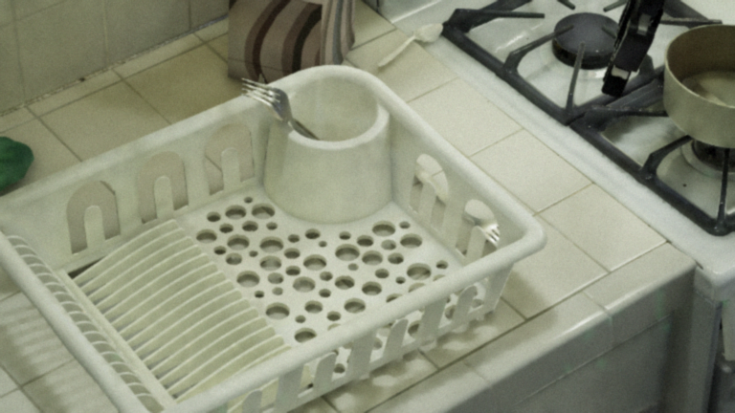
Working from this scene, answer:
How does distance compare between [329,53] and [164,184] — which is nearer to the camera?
[164,184]

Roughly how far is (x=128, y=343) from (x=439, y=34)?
622 mm

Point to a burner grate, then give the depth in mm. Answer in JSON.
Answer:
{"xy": [457, 26], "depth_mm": 2424}

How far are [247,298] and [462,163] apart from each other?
249mm

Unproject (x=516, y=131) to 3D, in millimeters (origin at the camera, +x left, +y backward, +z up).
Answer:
(-162, -2278, 82)

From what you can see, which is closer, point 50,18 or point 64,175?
point 64,175

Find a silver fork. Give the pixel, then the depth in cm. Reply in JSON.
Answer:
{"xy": [281, 111], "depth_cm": 206.8}

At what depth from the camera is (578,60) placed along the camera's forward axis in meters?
2.342

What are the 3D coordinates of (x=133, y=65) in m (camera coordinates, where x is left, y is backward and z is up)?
(0.262, -2.348, 0.158)

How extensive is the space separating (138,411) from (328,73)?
0.497 m

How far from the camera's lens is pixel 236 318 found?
6.590 feet

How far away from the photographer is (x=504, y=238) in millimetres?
2023

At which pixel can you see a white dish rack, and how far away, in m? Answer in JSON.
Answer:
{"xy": [183, 277], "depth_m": 2.047}

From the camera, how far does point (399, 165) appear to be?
2.139 metres

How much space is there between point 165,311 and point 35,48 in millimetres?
388

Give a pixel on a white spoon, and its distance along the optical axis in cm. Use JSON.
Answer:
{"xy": [426, 31], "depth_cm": 242.2}

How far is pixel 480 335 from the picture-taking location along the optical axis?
2.048 m

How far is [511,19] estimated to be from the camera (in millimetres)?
2464

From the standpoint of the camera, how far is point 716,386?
7.278ft

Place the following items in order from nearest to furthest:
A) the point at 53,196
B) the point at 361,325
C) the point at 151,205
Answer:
the point at 361,325, the point at 53,196, the point at 151,205

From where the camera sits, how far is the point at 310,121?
85.99 inches
